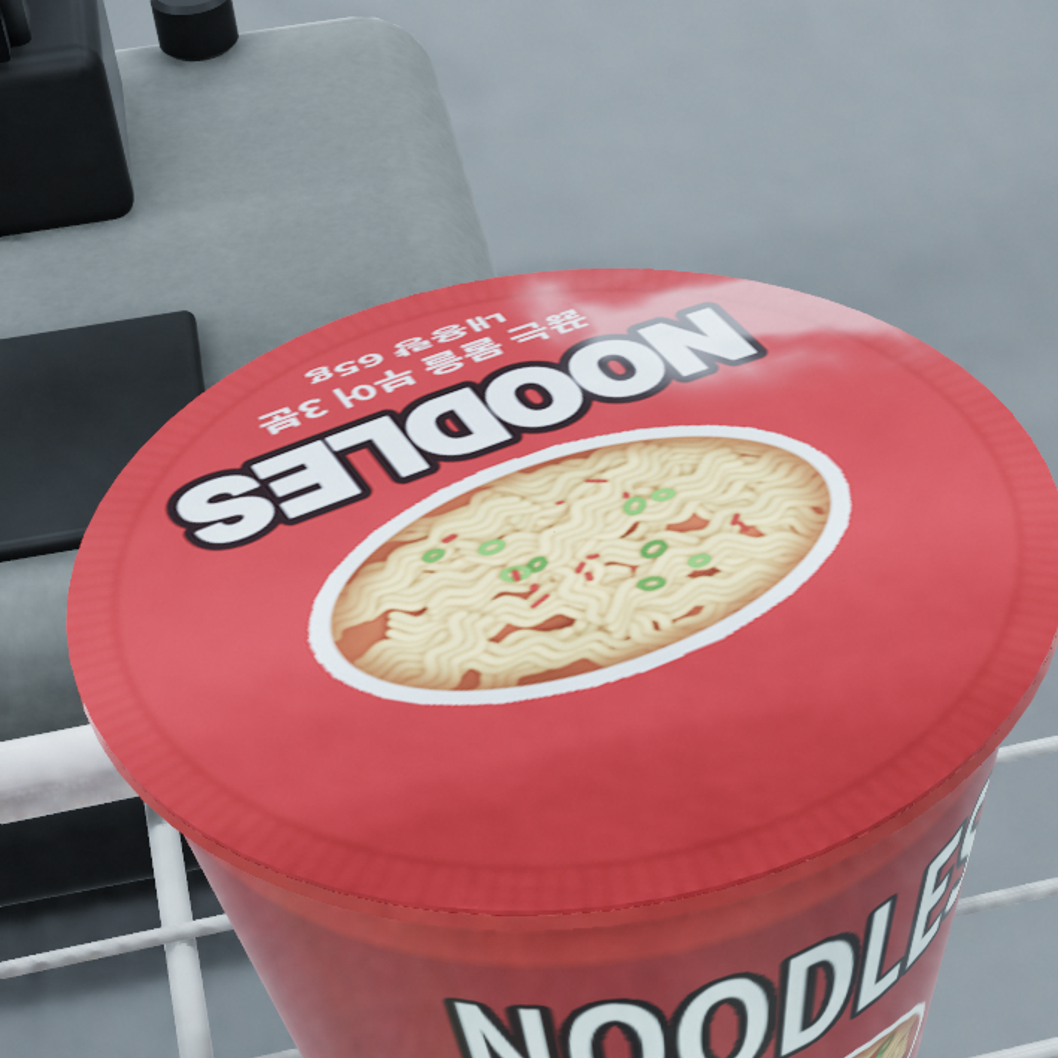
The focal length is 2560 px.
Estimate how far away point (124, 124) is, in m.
1.21
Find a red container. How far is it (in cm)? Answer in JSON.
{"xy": [499, 776], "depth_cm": 21.8}
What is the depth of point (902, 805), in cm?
21.5
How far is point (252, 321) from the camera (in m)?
1.11
